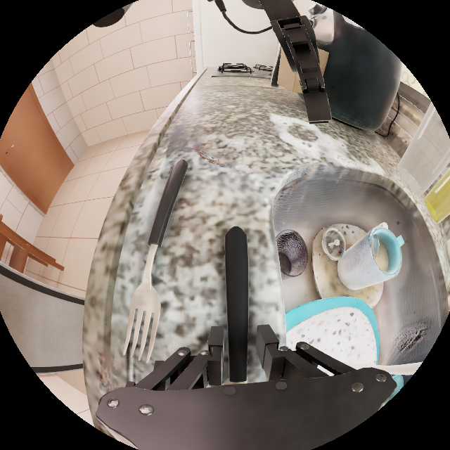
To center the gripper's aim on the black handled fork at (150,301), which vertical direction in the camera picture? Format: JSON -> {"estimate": "up"}
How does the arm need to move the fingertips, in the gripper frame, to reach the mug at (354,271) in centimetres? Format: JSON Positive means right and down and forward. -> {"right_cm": 19.3, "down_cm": -0.9, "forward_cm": 11.6}
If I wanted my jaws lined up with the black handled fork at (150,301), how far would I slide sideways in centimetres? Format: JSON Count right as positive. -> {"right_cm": -6.1}
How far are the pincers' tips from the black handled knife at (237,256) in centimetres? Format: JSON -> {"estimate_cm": 5.4}
